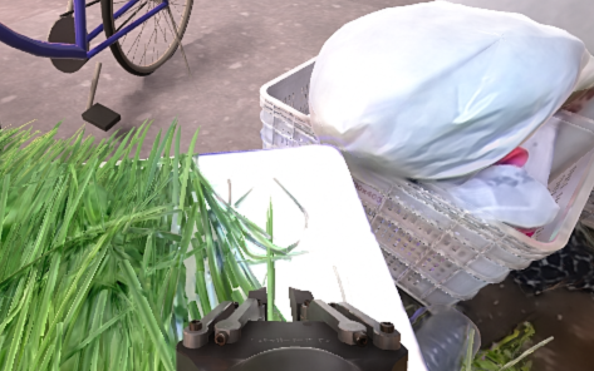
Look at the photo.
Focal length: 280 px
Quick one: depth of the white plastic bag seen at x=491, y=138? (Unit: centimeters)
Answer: 39.4 cm
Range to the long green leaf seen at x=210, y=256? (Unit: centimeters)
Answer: 27.0 cm
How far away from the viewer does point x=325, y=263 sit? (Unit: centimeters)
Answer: 29.5 cm
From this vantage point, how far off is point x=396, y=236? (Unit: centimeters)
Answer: 61.3 cm
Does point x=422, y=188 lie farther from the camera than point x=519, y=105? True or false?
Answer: true
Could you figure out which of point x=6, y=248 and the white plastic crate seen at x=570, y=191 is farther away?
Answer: the white plastic crate seen at x=570, y=191
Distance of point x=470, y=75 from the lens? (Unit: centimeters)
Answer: 37.2 cm
